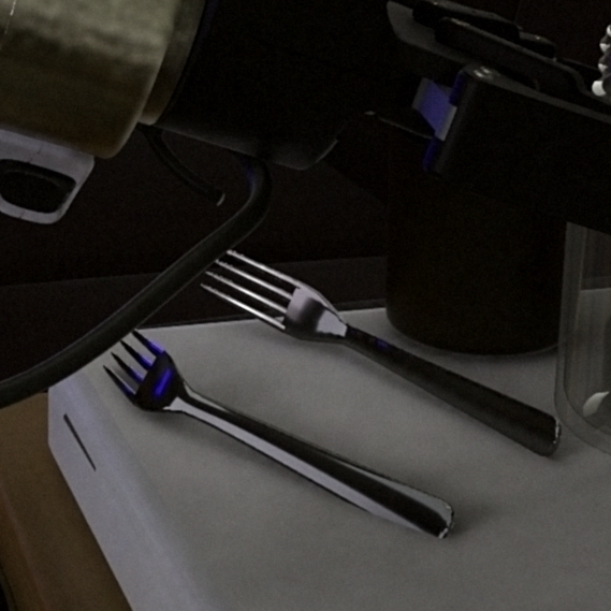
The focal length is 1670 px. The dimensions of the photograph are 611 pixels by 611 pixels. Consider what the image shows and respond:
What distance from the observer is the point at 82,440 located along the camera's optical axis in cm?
63.3

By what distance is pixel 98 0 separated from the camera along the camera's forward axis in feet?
1.357

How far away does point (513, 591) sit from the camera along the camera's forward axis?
0.513 m

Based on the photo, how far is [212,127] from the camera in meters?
0.451

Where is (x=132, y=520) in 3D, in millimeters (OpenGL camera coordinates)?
(-59, -73, -564)

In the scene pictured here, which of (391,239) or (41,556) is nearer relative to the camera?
(41,556)

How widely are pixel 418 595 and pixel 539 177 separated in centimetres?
15.0

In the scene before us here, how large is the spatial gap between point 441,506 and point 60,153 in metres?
0.181

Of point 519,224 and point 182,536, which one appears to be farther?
point 519,224

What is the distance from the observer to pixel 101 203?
69.71 inches

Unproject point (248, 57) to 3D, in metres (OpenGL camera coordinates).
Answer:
(-0.015, 0.064, -0.432)

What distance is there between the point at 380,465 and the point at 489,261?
0.125 meters

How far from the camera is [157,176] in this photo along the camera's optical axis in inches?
73.74

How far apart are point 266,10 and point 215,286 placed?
110.6 centimetres

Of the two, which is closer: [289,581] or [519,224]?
[289,581]

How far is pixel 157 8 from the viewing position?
0.418 m

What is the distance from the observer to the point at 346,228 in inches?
68.86

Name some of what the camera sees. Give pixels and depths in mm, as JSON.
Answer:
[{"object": "silver fork", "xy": [513, 415], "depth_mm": 621}]
